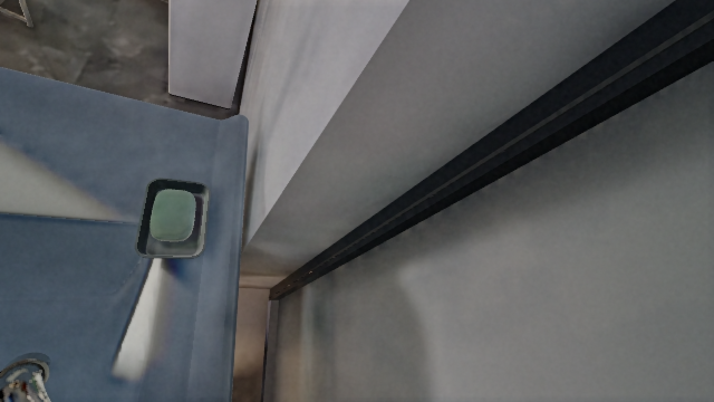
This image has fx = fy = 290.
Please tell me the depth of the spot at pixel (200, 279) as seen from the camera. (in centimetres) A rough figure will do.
45 centimetres.
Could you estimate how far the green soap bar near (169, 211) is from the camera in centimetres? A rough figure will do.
44 centimetres.
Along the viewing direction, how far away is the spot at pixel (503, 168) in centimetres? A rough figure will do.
25 centimetres.
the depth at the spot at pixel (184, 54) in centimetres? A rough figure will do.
122 centimetres.
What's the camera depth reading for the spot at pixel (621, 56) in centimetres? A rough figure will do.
18 centimetres.
